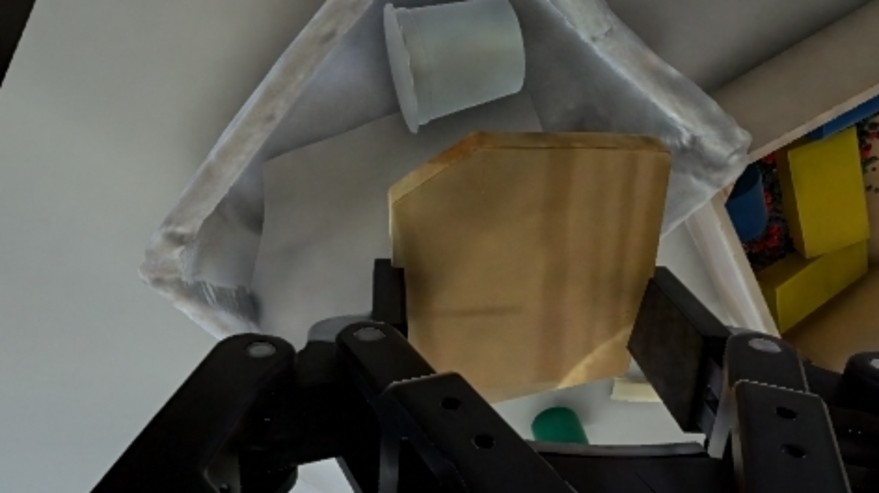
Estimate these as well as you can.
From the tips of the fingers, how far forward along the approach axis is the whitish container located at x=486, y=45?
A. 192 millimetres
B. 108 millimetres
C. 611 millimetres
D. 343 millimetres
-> B.
